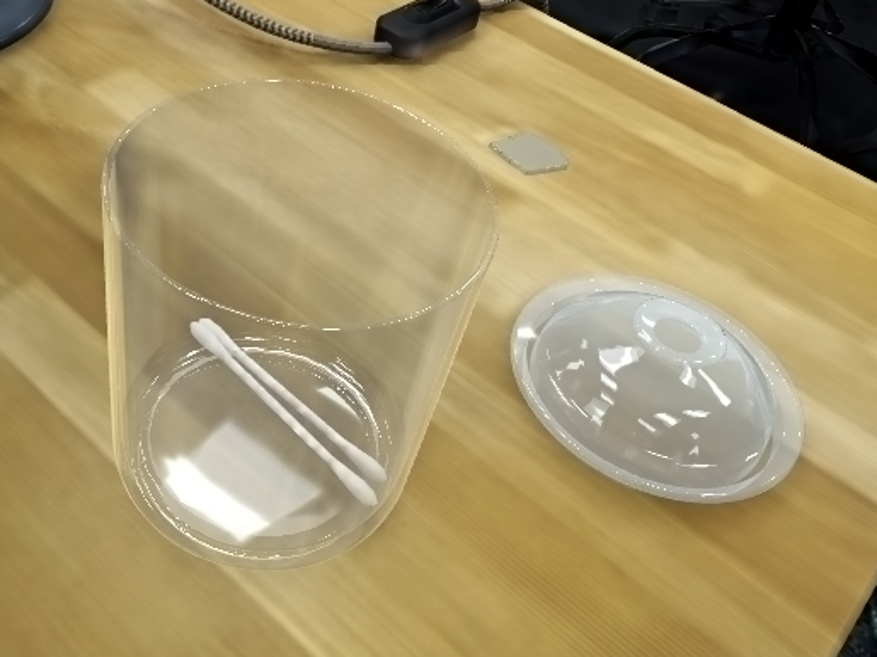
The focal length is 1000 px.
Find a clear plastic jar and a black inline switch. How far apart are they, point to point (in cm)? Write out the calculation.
Clear plastic jar: at (373, 232), depth ≈ 27.6 cm
Black inline switch: at (426, 34), depth ≈ 45.8 cm
Offset in the image plane ≈ 10.0 cm
Depth offset = 45.8 - 27.6 = 18.2 cm
Total distance = √(offset in the image plane² + depth offset²) = √(10.0² + 18.2²) = 20.8 cm
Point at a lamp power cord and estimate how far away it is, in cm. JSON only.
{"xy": [314, 39], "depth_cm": 44.6}
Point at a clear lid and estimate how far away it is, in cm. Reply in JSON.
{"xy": [664, 390], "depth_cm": 29.7}
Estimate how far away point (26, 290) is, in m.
0.323
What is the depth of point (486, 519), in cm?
28.0
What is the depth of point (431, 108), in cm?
43.6
